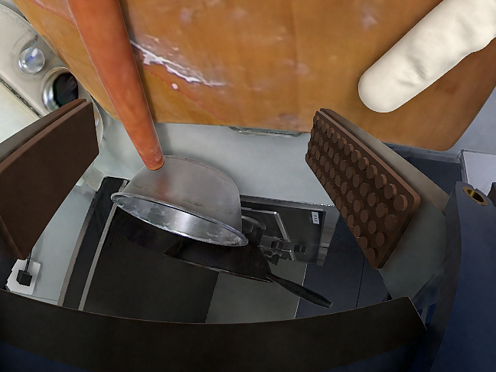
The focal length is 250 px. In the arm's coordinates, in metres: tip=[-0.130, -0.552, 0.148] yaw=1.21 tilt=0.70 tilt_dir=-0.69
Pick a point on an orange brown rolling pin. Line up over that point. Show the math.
Orange brown rolling pin: pixel (100, 12)
Going straight down, the gripper lands at: (248, 4)
Gap right in the picture ≈ -0.090 m
Gap up in the picture ≈ -0.003 m
Picture right, in the arm's axes = (cos(yaw), sin(yaw)) = (cos(1.21), sin(1.21)) = (0.353, 0.936)
Picture up, in the arm's axes = (-sin(yaw), cos(yaw)) = (-0.936, 0.353)
Move = gap right * picture right + gap up * picture up = -0.090 * (0.353, 0.936) + (-0.003) * (-0.936, 0.353) = (-0.029, -0.085) m
Goal = tip + move = (-0.130, -0.552) + (-0.029, -0.085) = (-0.159, -0.637) m
Distance to move = sqrt((-0.029)^2 + (-0.085)^2) = 0.090 m
Lined up before moving (within 0.02 m)? 0.090 >= 0.02, so no
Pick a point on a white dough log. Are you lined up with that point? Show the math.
White dough log: pixel (434, 36)
Going straight down, the gripper lands at: (248, 4)
Gap right in the picture ≈ 0.102 m
Gap up in the picture ≈ 0.038 m (measured parallel to the ground, though from here the point appears below the landing spot)
Picture right, in the arm's axes = (cos(yaw), sin(yaw)) = (cos(1.21), sin(1.21)) = (0.353, 0.936)
Picture up, in the arm's axes = (-sin(yaw), cos(yaw)) = (-0.936, 0.353)
Move = gap right * picture right + gap up * picture up = 0.102 * (0.353, 0.936) + 0.038 * (-0.936, 0.353) = (0.000, 0.109) m
Goal = tip + move = (-0.130, -0.552) + (0.000, 0.109) = (-0.130, -0.443) m
Distance to move = sqrt(0.000^2 + 0.109^2) = 0.109 m
Lined up (within 0.02 m)? 0.109 >= 0.02, so no
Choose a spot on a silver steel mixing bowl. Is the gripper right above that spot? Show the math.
Silver steel mixing bowl: pixel (209, 194)
Going straight down, the gripper lands at: (248, 4)
Gap right in the picture ≈ -0.003 m
Gap up in the picture ≈ -0.265 m
Picture right, in the arm's axes = (cos(yaw), sin(yaw)) = (cos(1.21), sin(1.21)) = (0.353, 0.936)
Picture up, in the arm's axes = (-sin(yaw), cos(yaw)) = (-0.936, 0.353)
Move = gap right * picture right + gap up * picture up = -0.003 * (0.353, 0.936) + (-0.265) * (-0.936, 0.353) = (0.247, -0.096) m
Goal = tip + move = (-0.130, -0.552) + (0.247, -0.096) = (0.117, -0.648) m
Distance to move = sqrt(0.247^2 + (-0.096)^2) = 0.265 m
Lined up (within 0.02 m)? 0.265 >= 0.02, so no
